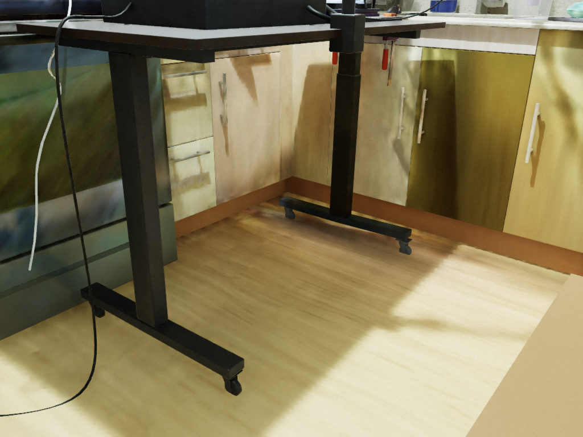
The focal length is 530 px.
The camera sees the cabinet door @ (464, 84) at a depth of 6.3 feet.
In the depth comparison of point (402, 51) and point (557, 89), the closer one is point (557, 89).
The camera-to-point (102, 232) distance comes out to 5.5 feet.
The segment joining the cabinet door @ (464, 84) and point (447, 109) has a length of 0.4 feet.
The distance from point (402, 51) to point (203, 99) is 2.6 feet.
